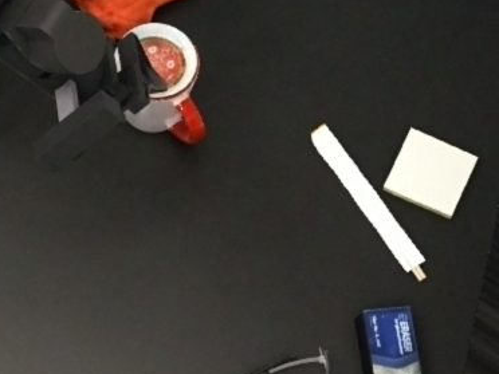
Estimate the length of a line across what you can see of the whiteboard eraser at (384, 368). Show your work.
Actual span ≈ 5.8 cm
Edge pixels: (363, 372), (419, 363)
Span in the image = √((419 − 363)² + (372 − 363)²) = 57 px
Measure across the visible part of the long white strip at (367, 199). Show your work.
Actual span ≈ 20.1 cm
Edge pixels: (316, 129), (425, 278)
Span in the image = √((425 − 316)² + (278 − 129)²) = 185 px
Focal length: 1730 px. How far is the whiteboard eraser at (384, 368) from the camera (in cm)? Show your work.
Distance from the camera = focal length × actual span ÷ span in the image = 1730 × 5.8 ÷ 57 = 176.0 cm
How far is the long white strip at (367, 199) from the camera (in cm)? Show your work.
Distance from the camera = focal length × actual span ÷ span in the image = 1730 × 20.1 ÷ 185 = 188.0 cm
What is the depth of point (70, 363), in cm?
182.4
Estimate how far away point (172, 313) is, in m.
1.84
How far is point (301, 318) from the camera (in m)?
1.84
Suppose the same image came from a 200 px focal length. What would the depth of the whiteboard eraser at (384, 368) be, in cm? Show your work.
Distance from the camera = focal length × actual span ÷ span in the image = 200 × 5.8 ÷ 57 = 20.4 cm
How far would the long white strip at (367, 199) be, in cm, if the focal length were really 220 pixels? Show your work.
Distance from the camera = focal length × actual span ÷ span in the image = 220 × 20.1 ÷ 185 = 23.9 cm
